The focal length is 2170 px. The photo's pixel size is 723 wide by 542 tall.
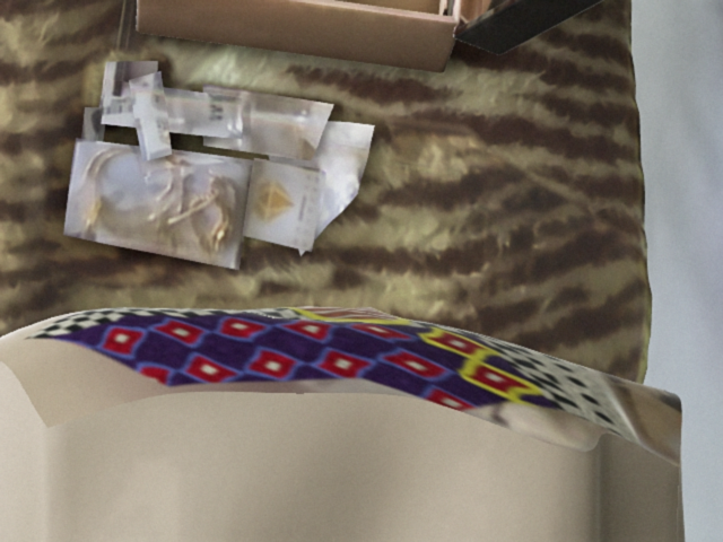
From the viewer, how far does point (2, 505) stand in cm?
72.3

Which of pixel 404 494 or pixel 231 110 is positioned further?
pixel 231 110

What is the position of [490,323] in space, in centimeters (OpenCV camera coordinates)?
(6.0, 2.4, 100.7)

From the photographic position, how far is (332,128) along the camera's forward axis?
1.025m

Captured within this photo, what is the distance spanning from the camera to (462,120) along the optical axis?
3.404 ft

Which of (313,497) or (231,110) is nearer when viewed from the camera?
(313,497)

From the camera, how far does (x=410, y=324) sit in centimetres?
76.7

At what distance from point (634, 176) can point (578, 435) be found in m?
0.323

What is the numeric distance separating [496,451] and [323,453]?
58 mm

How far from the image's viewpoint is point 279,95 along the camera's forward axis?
1.029 meters

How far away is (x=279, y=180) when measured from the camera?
101.0cm

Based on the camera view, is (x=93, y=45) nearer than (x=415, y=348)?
No

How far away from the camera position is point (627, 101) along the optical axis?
3.440 ft

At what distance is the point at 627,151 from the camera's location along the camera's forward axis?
3.404 feet

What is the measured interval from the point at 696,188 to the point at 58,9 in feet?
1.894

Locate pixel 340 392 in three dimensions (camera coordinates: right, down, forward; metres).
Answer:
(-0.007, 0.040, 0.724)

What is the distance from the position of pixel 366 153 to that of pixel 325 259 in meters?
0.057
